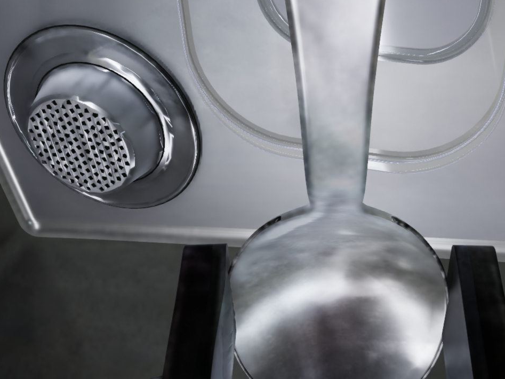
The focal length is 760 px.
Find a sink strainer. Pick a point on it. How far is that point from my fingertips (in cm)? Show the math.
Where the fingertips would meet: pixel (337, 276), depth ≈ 13.4 cm
Sink strainer: pixel (55, 76), depth ≈ 39.0 cm
Ahead = object depth - fingertip depth = 39.0 - 13.4 = 25.6 cm
Right of the fingertips ≈ -14.0 cm
Down from the fingertips ≈ -7.3 cm
Distance = sqrt(ahead^2 + right^2 + down^2) = sqrt(25.6^2 + (-14.0)^2 + (-7.3)^2) = 30.1 cm
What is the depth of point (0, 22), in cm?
39.0
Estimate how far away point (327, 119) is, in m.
0.08
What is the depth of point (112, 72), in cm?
38.5
